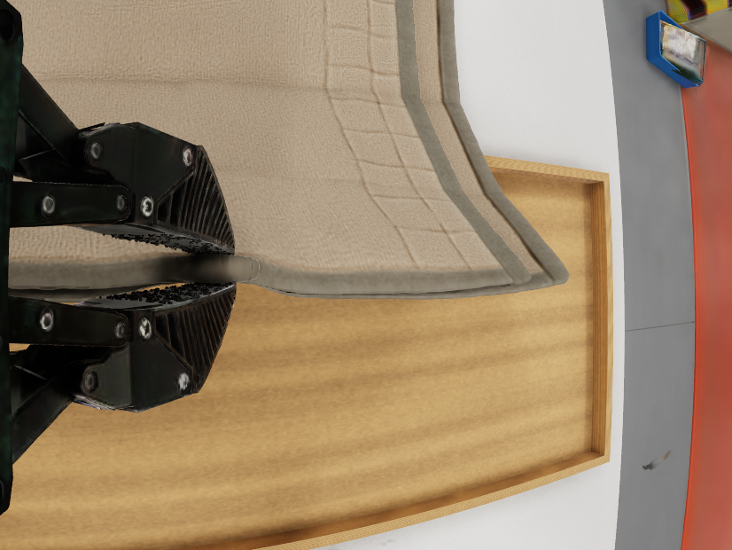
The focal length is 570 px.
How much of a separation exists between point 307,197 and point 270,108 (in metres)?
0.078

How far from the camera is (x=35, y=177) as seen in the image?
103 mm

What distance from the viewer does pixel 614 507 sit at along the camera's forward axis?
50.4 cm

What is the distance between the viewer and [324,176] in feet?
1.005

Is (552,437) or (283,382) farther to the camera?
(552,437)

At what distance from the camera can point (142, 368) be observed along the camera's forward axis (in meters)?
0.134

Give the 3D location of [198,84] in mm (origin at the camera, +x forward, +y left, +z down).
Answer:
(319, 102, -112)

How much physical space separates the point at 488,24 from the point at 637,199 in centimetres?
152.3

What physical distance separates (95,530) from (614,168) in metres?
0.519

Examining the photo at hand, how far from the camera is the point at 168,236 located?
15.6cm

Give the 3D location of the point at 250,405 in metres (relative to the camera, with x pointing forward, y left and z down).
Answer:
(0.340, 0.072, 0.080)

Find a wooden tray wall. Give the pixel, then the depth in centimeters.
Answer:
(542, 168), 42.5 centimeters

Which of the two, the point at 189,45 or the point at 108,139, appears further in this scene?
the point at 189,45

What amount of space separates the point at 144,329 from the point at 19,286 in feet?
0.283

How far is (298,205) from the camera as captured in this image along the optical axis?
0.919 ft

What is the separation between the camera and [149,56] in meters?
0.309

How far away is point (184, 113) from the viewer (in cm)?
29.9

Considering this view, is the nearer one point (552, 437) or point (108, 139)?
point (108, 139)
